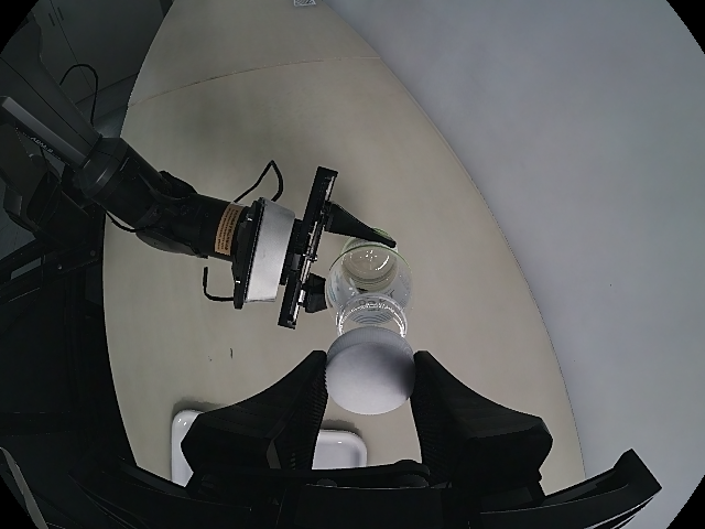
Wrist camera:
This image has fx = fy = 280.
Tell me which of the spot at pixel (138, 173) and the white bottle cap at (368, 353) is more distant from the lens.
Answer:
the spot at pixel (138, 173)
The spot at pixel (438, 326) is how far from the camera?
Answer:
39.0 cm
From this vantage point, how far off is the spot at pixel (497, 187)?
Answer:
44.6 cm
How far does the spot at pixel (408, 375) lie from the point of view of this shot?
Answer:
10.7 cm
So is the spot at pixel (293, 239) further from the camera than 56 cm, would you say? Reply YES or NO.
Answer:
NO
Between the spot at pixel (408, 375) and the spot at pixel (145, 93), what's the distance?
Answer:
85.4 cm
